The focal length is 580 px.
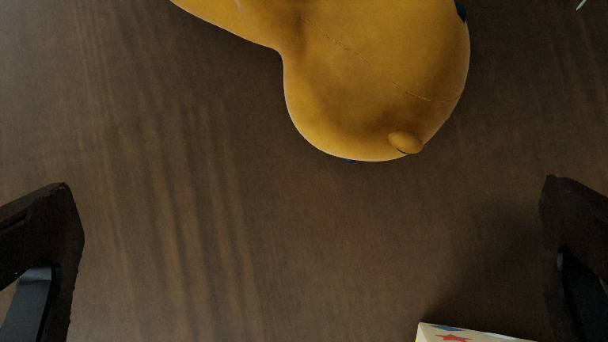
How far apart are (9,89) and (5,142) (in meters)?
0.02

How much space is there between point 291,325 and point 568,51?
0.494 feet

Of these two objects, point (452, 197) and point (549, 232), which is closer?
point (549, 232)

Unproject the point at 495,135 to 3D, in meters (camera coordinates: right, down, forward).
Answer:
(0.074, -0.014, 0.225)

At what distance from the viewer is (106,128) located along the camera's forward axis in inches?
9.26

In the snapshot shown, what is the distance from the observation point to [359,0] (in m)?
0.17

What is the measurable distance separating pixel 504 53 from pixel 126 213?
0.531 ft

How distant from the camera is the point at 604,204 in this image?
0.293ft

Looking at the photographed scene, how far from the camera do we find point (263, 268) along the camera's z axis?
0.23m

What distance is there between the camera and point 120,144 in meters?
0.23

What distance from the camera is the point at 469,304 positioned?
0.717 ft

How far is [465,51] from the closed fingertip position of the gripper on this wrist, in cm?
10.1

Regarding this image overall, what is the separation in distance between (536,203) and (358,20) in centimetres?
10.5

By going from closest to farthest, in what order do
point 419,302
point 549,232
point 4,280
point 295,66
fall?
point 4,280 < point 549,232 < point 295,66 < point 419,302

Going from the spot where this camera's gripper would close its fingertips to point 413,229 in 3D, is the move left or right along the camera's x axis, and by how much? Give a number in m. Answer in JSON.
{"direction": "right", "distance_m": 0.041}

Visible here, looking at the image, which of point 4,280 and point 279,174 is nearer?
point 4,280

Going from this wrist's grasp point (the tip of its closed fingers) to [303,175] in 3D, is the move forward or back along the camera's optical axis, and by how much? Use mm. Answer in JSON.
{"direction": "forward", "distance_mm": 120}

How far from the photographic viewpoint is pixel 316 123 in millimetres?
188

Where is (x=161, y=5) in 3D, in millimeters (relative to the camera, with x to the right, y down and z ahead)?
(-59, -68, 239)

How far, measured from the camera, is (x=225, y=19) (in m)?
0.20

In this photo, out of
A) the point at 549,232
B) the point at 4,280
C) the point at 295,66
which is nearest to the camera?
the point at 4,280

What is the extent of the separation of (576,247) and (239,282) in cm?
15.3

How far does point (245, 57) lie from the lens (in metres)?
0.23

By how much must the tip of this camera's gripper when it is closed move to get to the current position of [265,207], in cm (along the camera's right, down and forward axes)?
(-1.6, 0.6, 11.9)

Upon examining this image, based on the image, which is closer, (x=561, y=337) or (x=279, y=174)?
(x=561, y=337)

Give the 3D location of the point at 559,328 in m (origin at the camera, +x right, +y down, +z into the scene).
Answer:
(0.043, 0.027, 0.099)
